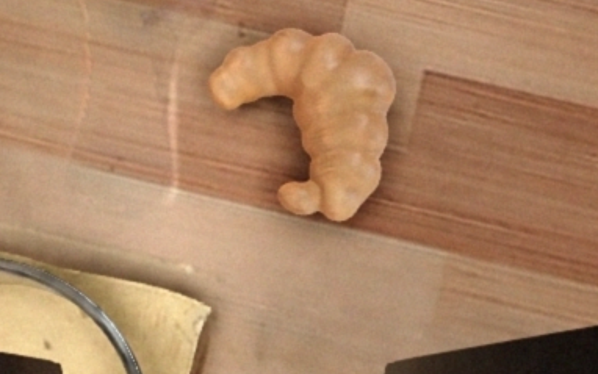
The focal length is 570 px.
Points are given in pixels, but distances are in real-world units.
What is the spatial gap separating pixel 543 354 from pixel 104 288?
0.453 feet

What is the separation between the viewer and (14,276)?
14.5 centimetres

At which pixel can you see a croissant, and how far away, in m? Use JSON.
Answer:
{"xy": [332, 108], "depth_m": 0.173}

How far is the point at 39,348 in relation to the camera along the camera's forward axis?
16.1 cm

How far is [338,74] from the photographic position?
0.173 meters

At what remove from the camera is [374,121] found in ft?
0.577

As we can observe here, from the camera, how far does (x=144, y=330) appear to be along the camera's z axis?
0.539 ft

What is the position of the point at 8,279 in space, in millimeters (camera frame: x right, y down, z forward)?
(-84, 27, 153)

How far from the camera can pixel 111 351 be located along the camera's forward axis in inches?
6.39

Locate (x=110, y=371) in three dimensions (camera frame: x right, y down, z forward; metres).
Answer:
(-0.057, 0.056, 0.161)

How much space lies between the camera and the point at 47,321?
16.3 cm

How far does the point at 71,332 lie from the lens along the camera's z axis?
0.534ft
